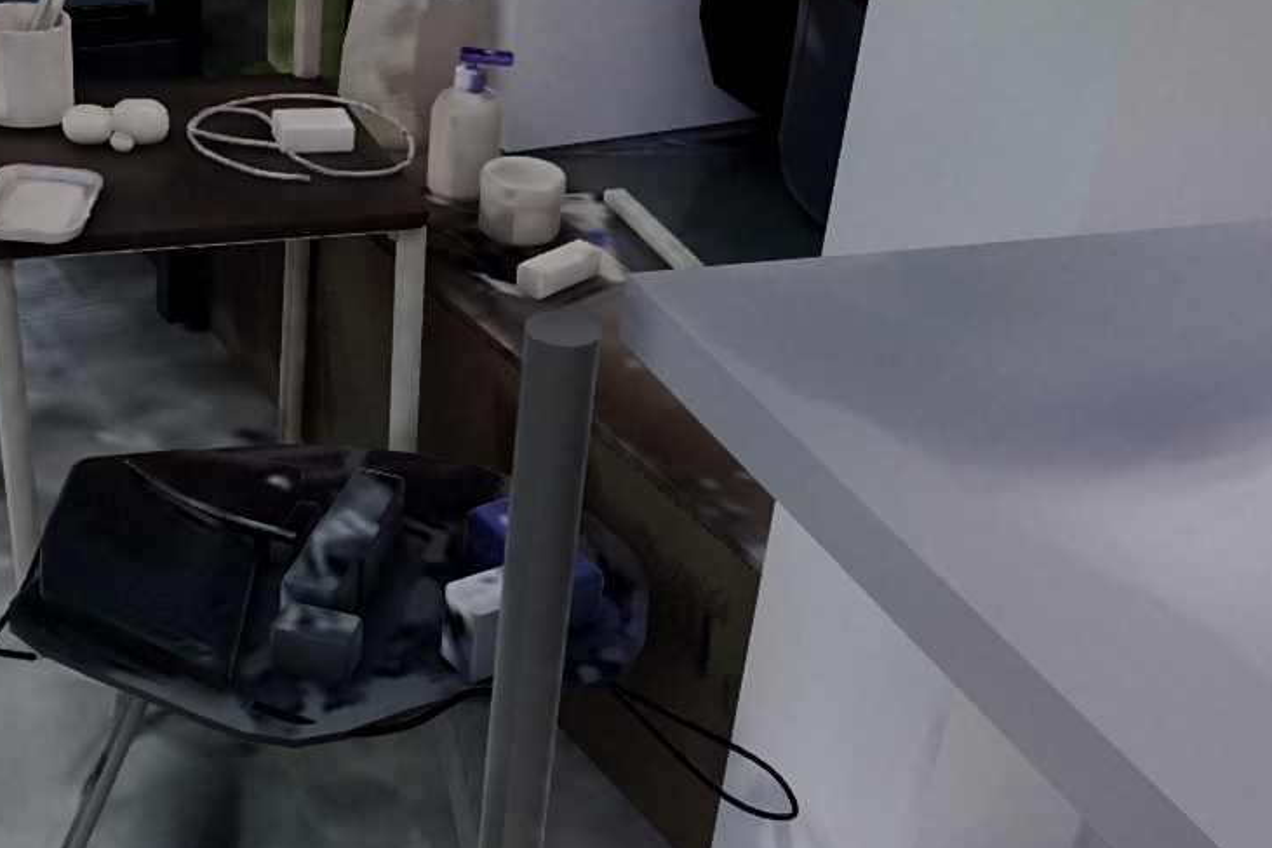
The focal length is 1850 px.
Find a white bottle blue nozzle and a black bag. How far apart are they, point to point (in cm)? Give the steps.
White bottle blue nozzle: pixel (455, 147), depth ≈ 185.7 cm
Black bag: pixel (138, 538), depth ≈ 142.9 cm
Offset across the image ≈ 43.5 cm
Depth offset = 185.7 − 142.9 = 42.8 cm
Total distance = √(offset across the image² + depth offset²) = √(43.5² + 42.8²) = 61.0 cm
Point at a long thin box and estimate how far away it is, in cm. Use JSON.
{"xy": [665, 239], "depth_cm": 183.8}
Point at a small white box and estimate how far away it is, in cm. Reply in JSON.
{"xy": [582, 255], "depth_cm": 175.4}
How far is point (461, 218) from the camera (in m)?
1.863
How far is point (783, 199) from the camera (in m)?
1.997
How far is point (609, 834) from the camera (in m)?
1.588
